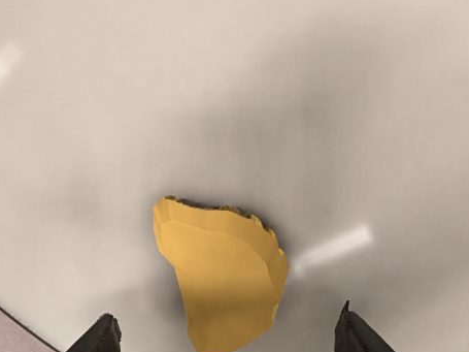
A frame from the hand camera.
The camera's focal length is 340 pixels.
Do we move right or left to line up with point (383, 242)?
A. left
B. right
B.
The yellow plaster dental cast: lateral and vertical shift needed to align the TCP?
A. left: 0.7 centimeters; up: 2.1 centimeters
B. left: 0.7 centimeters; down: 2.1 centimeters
A.
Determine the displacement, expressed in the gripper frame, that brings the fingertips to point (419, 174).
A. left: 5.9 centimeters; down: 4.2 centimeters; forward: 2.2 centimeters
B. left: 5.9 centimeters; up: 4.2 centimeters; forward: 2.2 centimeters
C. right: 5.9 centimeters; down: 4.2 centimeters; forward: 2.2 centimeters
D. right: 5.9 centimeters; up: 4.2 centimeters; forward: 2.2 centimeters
D.
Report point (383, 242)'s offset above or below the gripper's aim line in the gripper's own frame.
Up: 1.5 centimeters
